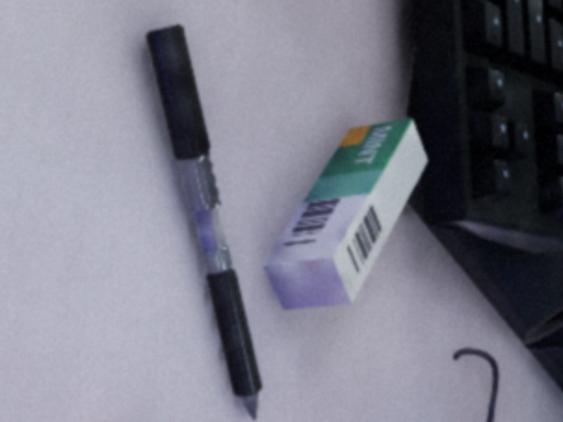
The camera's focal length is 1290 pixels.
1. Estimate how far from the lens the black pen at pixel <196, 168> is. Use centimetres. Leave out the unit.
39.9
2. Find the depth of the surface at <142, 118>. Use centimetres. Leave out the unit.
39.3
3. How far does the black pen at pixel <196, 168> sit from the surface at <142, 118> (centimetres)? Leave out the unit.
2.3
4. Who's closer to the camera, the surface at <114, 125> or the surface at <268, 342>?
surface at <114, 125>
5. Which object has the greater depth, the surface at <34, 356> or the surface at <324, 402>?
surface at <324, 402>
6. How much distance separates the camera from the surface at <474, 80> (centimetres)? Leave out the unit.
53.7
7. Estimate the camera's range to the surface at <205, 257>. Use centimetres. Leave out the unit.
40.7
